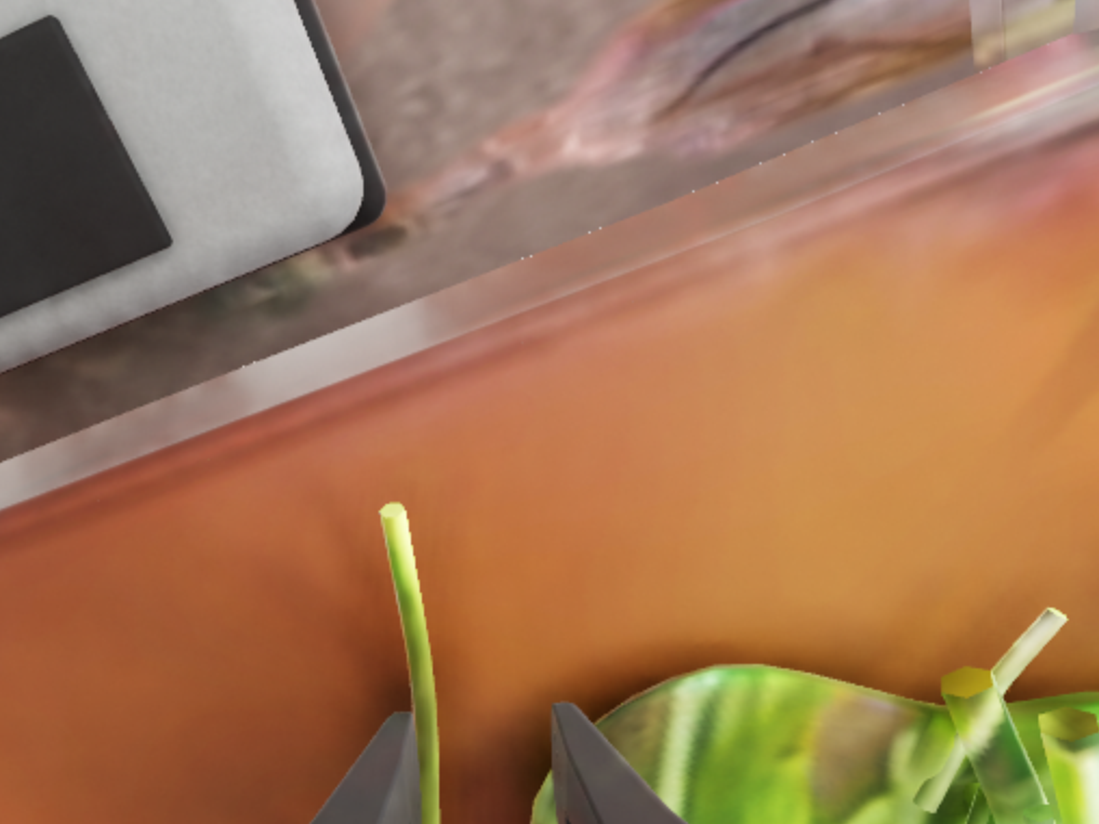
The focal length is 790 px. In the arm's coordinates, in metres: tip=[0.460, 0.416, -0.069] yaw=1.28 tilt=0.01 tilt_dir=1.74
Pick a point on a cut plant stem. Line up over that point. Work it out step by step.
Cut plant stem: at (422, 660)
Spot straight below the gripper: (480, 688)
Offset right in the image ≈ -0.008 m
Offset up in the image ≈ 0.010 m
Image right, in the arm's axes = (cos(yaw), sin(yaw)) = (cos(1.28), sin(1.28)) = (0.287, 0.958)
Image up, in the arm's axes = (-sin(yaw), cos(yaw)) = (-0.958, 0.287)
Move = offset right × image right + offset up × image up = -0.008 × (0.287, 0.958) + 0.010 × (-0.958, 0.287) = (-0.012, -0.005) m
Goal = tip + move = (0.460, 0.416) + (-0.012, -0.005) = (0.448, 0.411) m
Distance to move = √((-0.012)² + (-0.005)²) = 0.013 m
Already lined up (within 0.02 m)? 0.013 < 0.02, so yes
